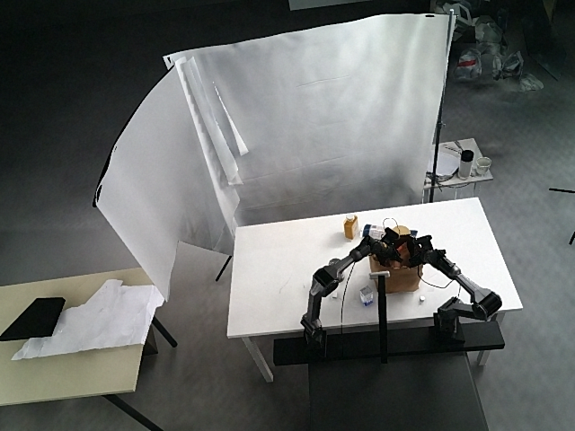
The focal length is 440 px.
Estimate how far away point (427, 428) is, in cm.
183.0
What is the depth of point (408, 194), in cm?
281.5
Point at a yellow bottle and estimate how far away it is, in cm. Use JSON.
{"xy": [348, 230], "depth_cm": 239.3}
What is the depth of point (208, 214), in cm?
260.1
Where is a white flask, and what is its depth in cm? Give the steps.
Pixel: (464, 162)
Edges: (463, 177), (468, 150)
Size in pixels = sqrt((468 - 463)^2 + (177 - 150)^2) = 27 px
Real size ≈ 17.8 cm
Distance from the camera = focal length * real size / size in pixels = 440 * 17.8 / 27 = 290.1 cm
